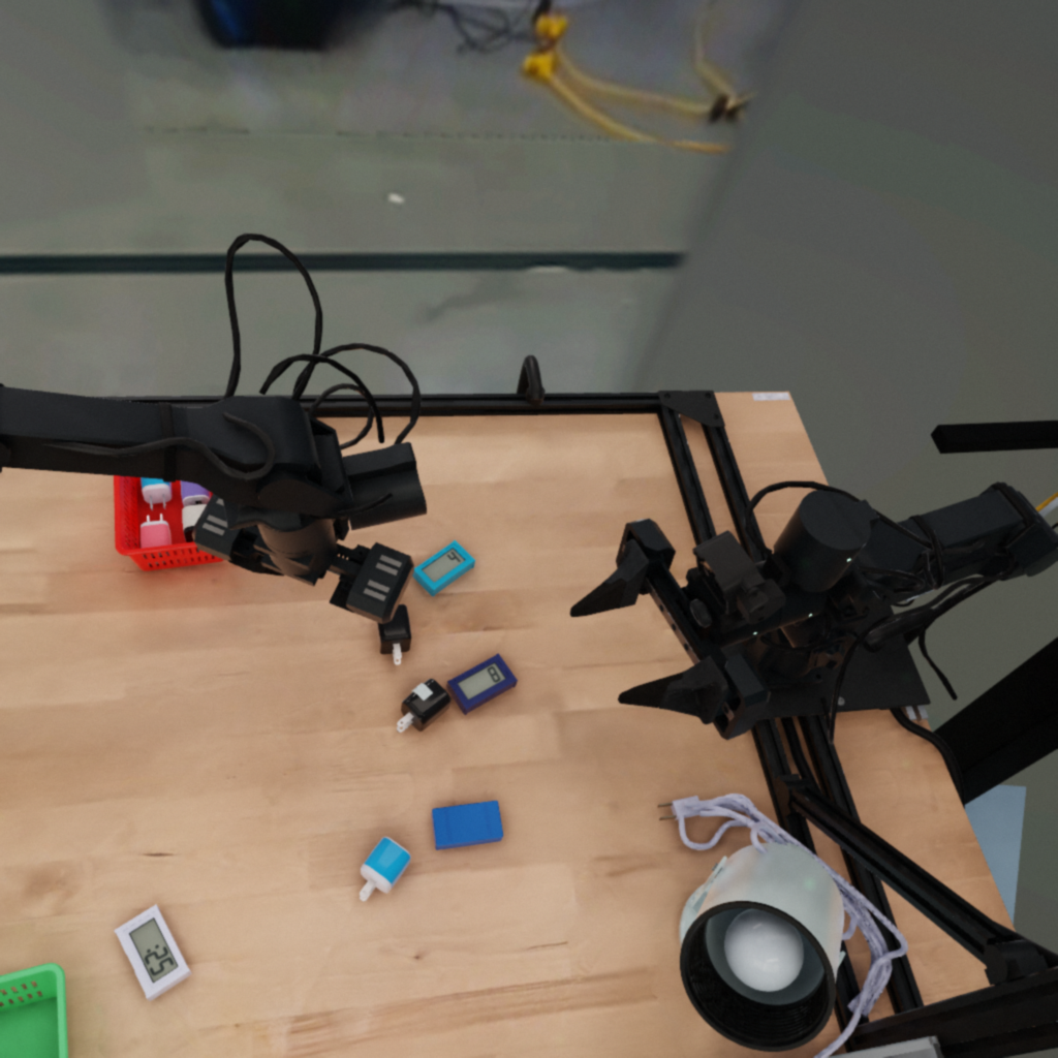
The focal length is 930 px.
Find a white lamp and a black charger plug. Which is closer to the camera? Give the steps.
White lamp: pixel (755, 965), depth: about 67.7 cm
Black charger plug: pixel (426, 704), depth: about 87.3 cm
Depths: 67.7 < 87.3
Answer: white lamp
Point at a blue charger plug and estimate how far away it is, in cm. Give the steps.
Position in the image: (379, 865)
Endpoints: (360, 899), (399, 845)
Apparent span = sqrt((399 - 360)^2 + (899 - 845)^2) = 67 px
Physical span: about 5.5 cm
Depth = focal length * physical span / apparent span = 930 * 5.5 / 67 = 76.3 cm
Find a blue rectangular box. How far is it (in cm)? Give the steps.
Position in the image: (448, 825)
Endpoints: (433, 829), (500, 820)
Apparent span = sqrt((500 - 433)^2 + (829 - 820)^2) = 68 px
Physical span: about 6.1 cm
Depth = focal length * physical span / apparent span = 930 * 6.1 / 68 = 83.4 cm
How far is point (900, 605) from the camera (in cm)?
200.6
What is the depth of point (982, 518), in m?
0.843
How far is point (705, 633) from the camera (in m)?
0.760
